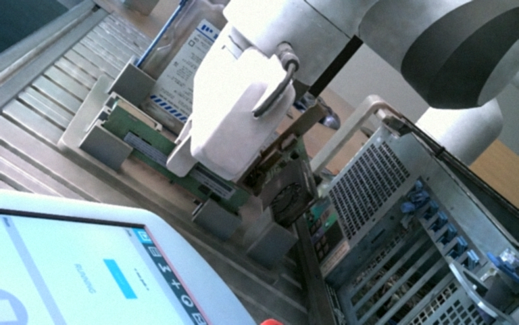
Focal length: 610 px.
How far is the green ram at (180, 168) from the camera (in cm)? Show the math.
True size ≈ 13.0 cm
Endpoints: (108, 120), (239, 208)
Size in pixels = √((239 − 108)² + (208 − 120)²) = 158 px
Depth = focal length × true size / size in pixels = 610 × 13.0 / 158 = 50.2 cm
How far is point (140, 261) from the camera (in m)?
0.35
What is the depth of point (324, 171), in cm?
105.7
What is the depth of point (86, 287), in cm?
29.5
